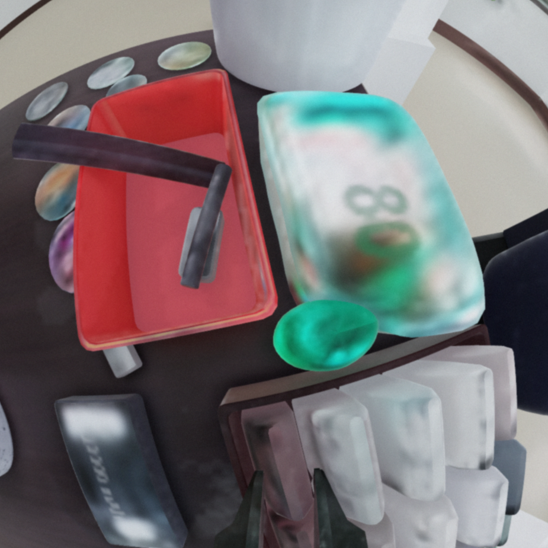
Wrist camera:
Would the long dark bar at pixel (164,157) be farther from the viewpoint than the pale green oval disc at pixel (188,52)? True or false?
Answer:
False.
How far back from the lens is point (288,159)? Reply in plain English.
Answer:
11.9 cm, roughly.
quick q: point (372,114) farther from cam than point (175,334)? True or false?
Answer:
True.
